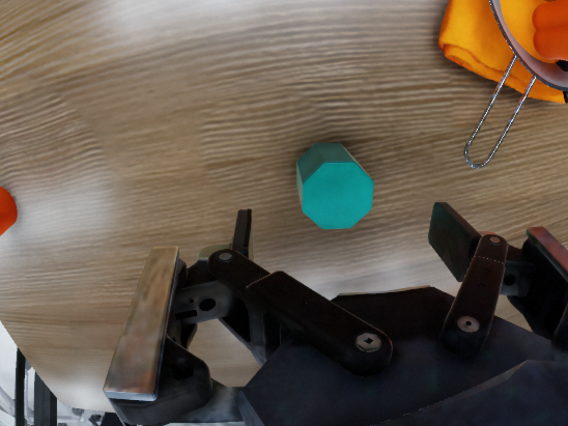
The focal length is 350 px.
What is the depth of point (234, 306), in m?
0.112
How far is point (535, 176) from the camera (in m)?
0.217
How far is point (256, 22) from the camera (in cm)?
18.1
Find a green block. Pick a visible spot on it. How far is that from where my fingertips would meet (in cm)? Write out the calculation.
Where the fingertips would meet: pixel (341, 211), depth ≈ 16.8 cm
Green block: pixel (330, 194), depth ≈ 17.5 cm
Forward = object depth - fingertip depth = 17.5 - 16.8 = 0.7 cm
Right of the fingertips ≈ -0.5 cm
Down from the fingertips ≈ -0.8 cm
Straight-line distance = √(forward² + right² + down²) = √(0.7² + (-0.5)² + (-0.8)²) = 1.2 cm
